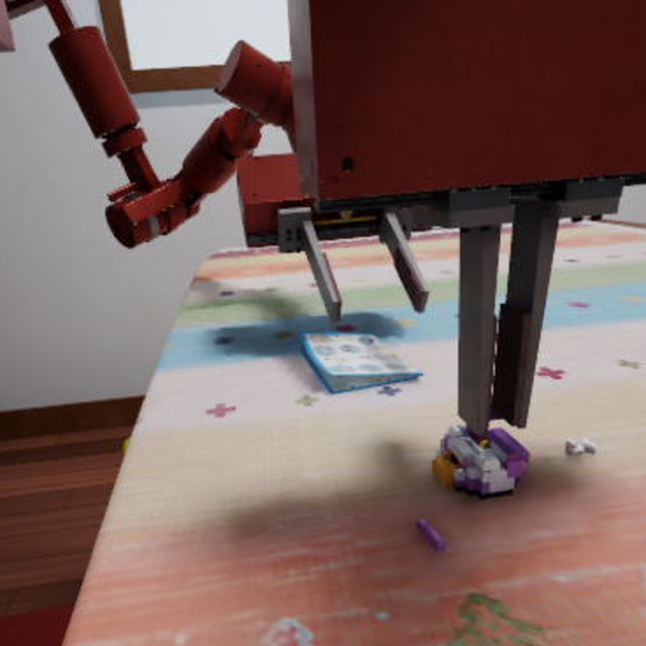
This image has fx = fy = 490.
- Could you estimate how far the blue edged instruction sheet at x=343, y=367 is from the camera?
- around 366 millimeters
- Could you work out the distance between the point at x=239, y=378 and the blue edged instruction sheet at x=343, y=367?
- around 82 millimeters
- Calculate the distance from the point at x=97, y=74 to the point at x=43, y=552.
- around 1183 millimeters
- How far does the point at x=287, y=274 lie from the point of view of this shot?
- around 743 millimeters
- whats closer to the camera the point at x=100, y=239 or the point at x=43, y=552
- the point at x=43, y=552
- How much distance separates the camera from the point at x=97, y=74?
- around 620 millimeters
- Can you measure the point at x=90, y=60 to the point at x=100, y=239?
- around 1155 millimeters
